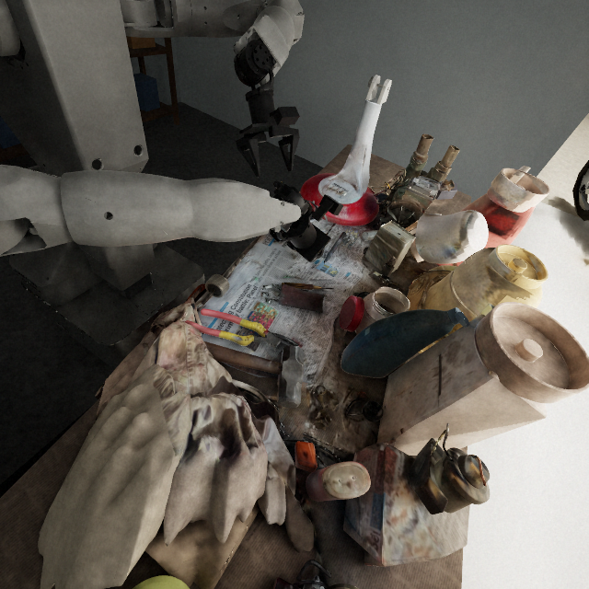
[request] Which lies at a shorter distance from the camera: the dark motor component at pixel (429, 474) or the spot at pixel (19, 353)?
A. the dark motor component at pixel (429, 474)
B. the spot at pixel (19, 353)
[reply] A
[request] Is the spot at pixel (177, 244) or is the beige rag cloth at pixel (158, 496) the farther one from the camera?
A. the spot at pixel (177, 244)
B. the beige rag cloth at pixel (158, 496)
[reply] A
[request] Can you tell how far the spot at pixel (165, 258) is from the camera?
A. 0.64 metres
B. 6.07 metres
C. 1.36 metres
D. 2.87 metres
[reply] C
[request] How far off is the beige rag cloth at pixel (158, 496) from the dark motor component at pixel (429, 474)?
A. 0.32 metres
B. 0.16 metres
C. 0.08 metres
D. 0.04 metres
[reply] A
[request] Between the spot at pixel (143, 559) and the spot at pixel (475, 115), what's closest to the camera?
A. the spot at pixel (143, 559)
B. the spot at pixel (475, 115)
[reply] A
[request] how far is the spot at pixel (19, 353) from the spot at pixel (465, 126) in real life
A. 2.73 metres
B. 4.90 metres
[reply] A
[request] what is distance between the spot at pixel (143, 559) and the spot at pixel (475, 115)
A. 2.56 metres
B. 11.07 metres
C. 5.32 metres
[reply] A
